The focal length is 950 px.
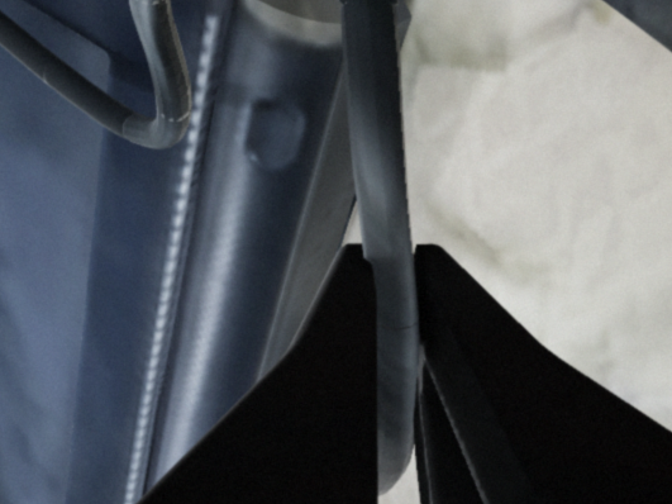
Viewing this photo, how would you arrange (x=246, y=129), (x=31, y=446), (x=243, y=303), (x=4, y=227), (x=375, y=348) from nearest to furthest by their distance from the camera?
(x=375, y=348) < (x=246, y=129) < (x=243, y=303) < (x=4, y=227) < (x=31, y=446)

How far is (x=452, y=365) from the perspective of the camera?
8.6cm

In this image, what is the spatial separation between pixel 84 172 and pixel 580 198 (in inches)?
5.11

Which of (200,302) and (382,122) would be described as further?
(200,302)

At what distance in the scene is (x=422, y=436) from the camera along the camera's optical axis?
0.349ft

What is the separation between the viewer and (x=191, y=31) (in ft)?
0.661

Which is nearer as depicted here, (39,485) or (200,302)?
(200,302)

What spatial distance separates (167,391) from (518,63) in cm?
13.6

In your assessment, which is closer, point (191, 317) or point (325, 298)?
point (325, 298)

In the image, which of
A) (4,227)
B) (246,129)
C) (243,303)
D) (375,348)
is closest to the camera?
(375,348)

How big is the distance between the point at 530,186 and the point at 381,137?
14.6 cm

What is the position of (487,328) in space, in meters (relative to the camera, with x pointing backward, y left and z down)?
(-0.086, -0.014, 0.007)

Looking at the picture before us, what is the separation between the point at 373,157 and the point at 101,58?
0.149m

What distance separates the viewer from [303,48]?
0.645ft

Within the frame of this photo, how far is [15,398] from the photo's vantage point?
0.333m

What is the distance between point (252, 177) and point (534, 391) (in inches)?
6.01

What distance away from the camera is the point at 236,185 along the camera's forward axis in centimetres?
22.2

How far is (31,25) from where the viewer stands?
0.240m

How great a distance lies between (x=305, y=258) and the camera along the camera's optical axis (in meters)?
0.249

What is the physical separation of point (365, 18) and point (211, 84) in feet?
0.384

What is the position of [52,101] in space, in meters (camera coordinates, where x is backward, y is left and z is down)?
(-0.249, 0.075, -0.040)

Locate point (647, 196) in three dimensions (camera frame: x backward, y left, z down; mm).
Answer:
(-222, -73, -13)

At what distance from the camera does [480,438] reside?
0.248ft
